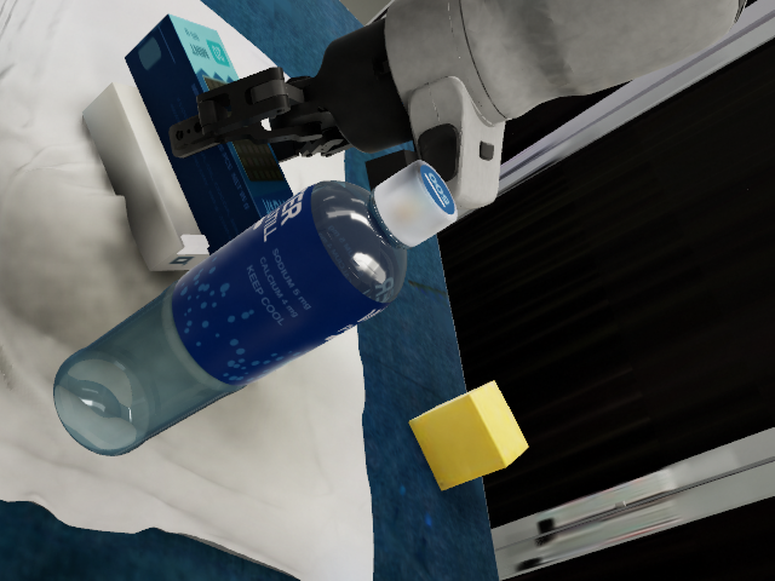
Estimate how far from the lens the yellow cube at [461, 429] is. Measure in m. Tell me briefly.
The yellow cube at [461, 429] sits 0.670 m from the camera.
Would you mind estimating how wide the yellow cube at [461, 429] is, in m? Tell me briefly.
A gripper closing on the yellow cube at [461, 429] needs an opening of about 0.094 m.
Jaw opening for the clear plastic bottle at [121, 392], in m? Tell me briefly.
The width of the clear plastic bottle at [121, 392] is 0.063 m.
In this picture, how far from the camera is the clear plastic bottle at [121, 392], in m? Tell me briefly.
The z-distance from the camera to the clear plastic bottle at [121, 392] is 0.371 m.
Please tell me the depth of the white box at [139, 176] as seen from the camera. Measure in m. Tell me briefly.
Along the camera's viewing axis, the white box at [139, 176] is 0.511 m out.
